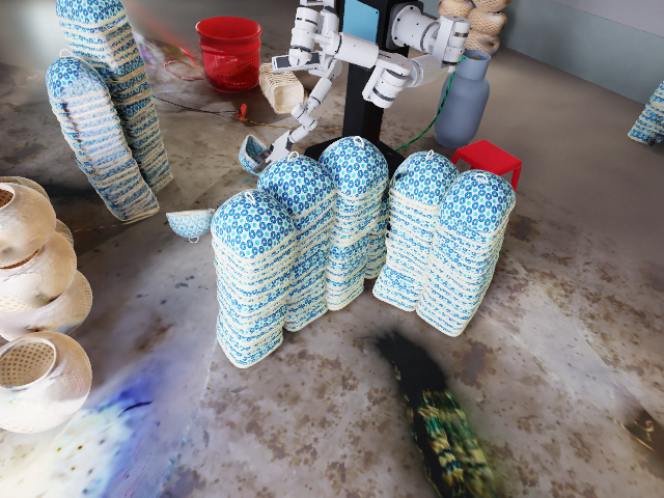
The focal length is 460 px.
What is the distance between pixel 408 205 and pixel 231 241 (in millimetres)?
691

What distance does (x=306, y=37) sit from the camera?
1279 millimetres

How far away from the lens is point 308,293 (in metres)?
1.799

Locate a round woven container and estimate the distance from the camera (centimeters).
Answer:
(54, 387), 145.9 centimeters

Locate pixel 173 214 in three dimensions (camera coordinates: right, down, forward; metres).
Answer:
(-0.730, -0.160, 2.100)

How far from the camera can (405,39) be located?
1.759m

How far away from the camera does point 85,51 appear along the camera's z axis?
1.927m

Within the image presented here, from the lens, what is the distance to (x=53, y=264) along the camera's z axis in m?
1.602

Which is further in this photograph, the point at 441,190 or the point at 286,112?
the point at 286,112

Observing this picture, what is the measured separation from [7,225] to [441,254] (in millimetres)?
1449

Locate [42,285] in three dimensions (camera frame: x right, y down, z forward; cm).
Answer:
(-99.7, 12.7, 156.5)

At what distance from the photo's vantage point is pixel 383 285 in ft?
6.591

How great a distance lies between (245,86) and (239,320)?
2404mm

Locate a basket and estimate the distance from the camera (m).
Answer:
(305, 174), 1.450 m

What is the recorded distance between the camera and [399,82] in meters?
1.434

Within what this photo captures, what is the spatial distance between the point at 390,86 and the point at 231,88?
2.286 m

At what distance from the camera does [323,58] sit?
7.596 feet

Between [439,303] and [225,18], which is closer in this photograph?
[439,303]

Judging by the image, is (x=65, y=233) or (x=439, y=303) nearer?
(x=439, y=303)
